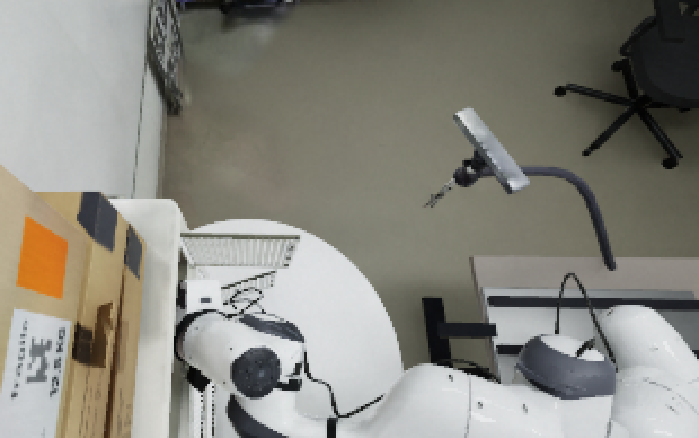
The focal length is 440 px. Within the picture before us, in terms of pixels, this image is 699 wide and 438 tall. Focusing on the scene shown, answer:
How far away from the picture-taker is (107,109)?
126.6cm

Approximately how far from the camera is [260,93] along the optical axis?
2482 millimetres

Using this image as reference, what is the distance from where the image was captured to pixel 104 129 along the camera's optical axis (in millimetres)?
1245

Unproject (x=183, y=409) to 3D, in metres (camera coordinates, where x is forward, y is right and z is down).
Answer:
(0.748, -0.309, 0.337)

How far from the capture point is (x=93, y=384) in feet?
1.294

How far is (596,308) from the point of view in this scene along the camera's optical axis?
1393mm

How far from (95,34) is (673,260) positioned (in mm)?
1744

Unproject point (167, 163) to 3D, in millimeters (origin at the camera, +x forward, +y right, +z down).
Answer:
(2222, -1033, -305)

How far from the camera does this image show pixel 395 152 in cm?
252.4

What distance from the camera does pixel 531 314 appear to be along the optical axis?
1.369 meters

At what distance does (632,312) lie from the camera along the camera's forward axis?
3.165 ft

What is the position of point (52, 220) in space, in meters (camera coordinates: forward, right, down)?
(0.308, -0.248, 0.002)

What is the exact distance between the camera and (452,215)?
2.465 metres

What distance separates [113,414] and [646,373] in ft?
2.516
